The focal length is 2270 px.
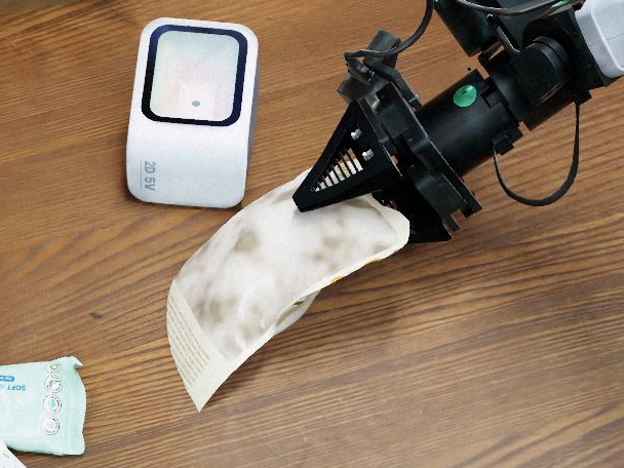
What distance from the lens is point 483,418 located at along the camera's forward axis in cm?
156.8

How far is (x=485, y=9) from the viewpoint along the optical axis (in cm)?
143.7

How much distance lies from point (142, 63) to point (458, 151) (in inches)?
10.70

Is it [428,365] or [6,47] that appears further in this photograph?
[6,47]

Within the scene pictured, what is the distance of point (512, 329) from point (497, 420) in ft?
0.278

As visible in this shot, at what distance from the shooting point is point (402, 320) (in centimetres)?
162.7

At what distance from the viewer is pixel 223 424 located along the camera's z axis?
155.6 centimetres

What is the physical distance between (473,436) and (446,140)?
20.4 centimetres

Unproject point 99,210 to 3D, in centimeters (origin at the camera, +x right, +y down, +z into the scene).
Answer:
(-15.9, -1.7, 169.2)

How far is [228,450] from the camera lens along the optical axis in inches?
60.67

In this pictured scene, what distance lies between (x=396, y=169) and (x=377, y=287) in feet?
0.475

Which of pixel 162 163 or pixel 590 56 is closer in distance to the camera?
pixel 590 56

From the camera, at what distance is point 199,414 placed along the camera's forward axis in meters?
1.562

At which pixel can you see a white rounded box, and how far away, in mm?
[210,77], 1720 mm

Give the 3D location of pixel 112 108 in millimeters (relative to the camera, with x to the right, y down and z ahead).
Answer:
(-155, -98, 1769)

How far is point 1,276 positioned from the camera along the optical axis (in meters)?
1.643

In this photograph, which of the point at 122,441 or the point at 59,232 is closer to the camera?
the point at 122,441

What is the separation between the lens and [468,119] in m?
1.551
